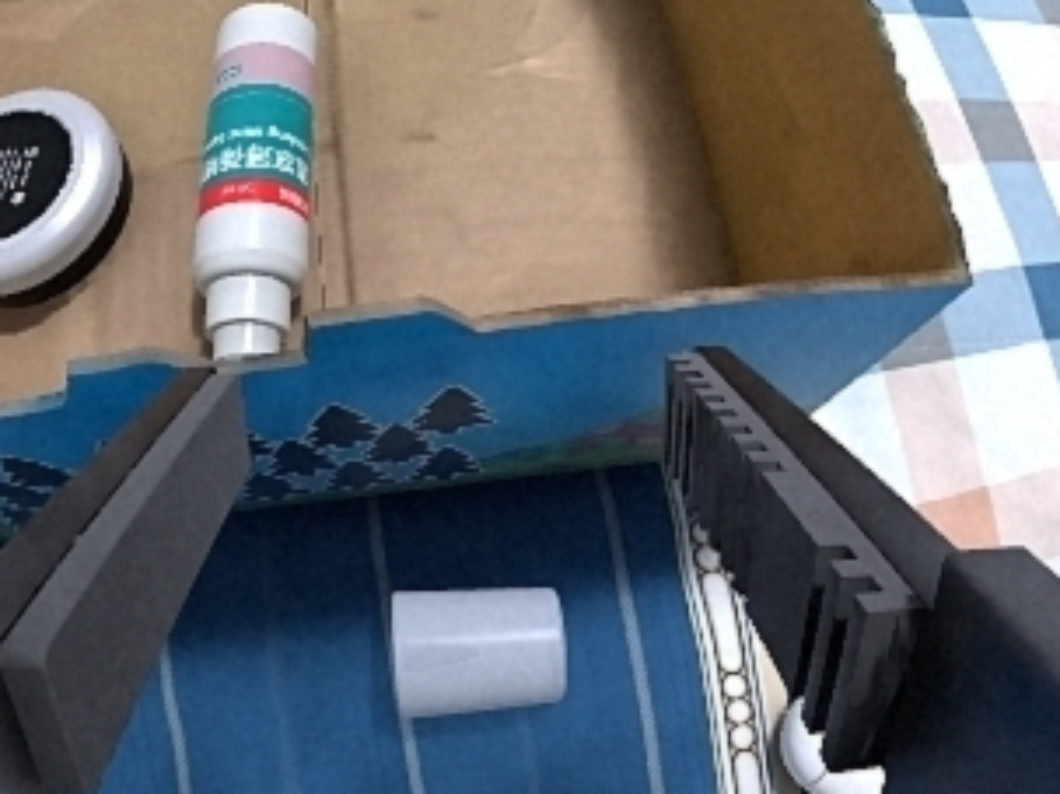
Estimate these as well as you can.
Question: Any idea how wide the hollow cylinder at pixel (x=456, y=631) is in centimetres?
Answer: 3.1

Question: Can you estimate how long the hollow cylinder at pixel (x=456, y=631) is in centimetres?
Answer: 4.3

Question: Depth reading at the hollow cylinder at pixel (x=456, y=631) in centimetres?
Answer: 22.6

